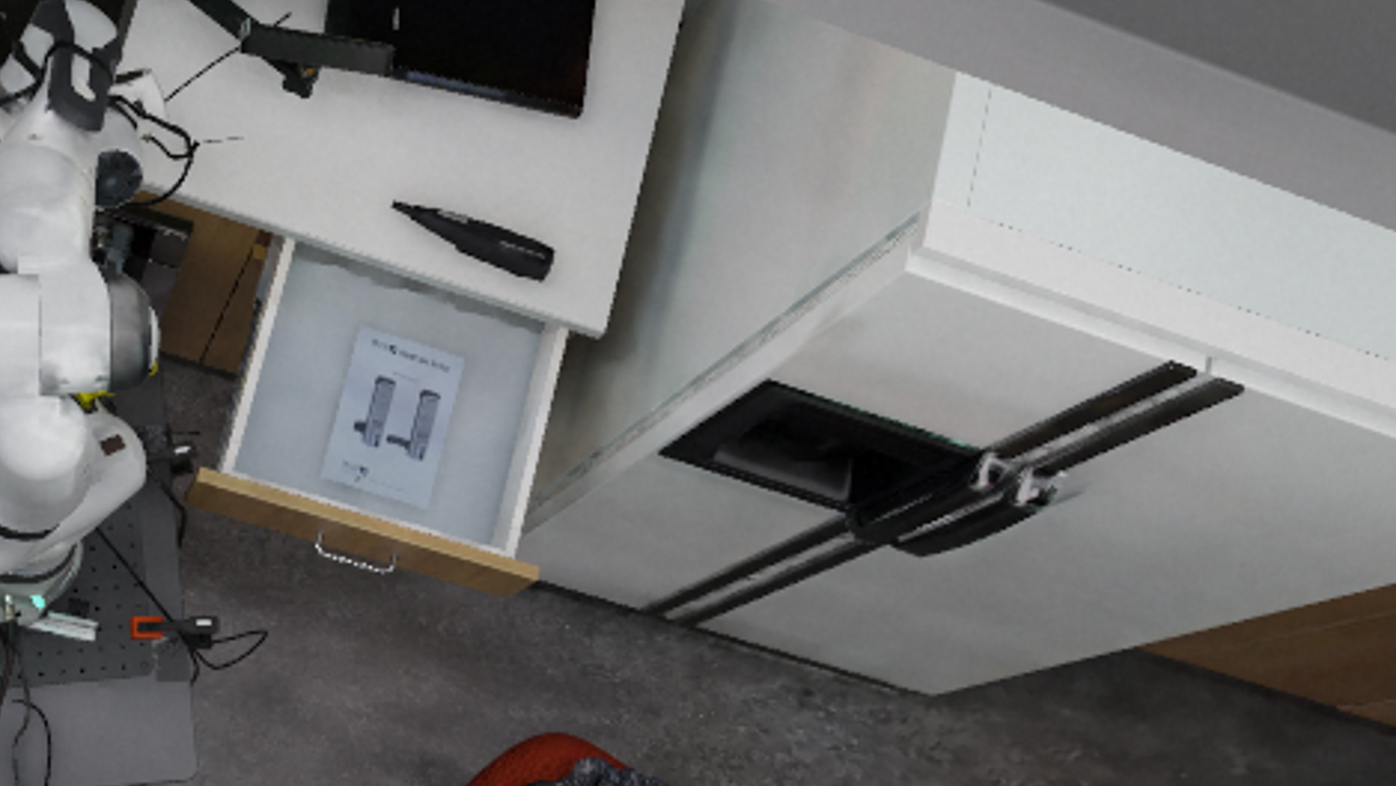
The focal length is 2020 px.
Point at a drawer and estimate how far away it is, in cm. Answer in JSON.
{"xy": [287, 424], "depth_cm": 266.4}
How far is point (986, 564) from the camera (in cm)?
267.6
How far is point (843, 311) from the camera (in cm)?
198.5
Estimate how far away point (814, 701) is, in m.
3.575
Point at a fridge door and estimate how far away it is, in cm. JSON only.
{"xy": [680, 486], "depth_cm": 266.4}
